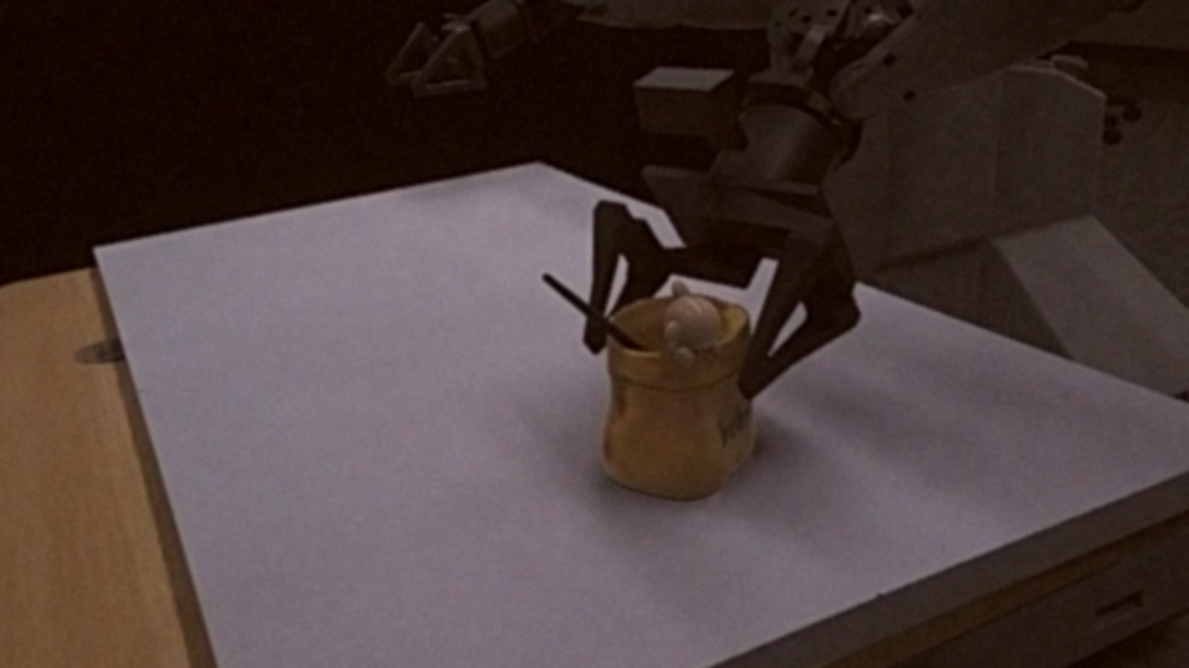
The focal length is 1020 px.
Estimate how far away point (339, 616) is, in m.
0.43
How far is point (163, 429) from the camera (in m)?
0.61
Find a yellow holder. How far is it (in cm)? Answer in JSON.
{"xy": [690, 377], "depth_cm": 46.9}
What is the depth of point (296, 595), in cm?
44.6
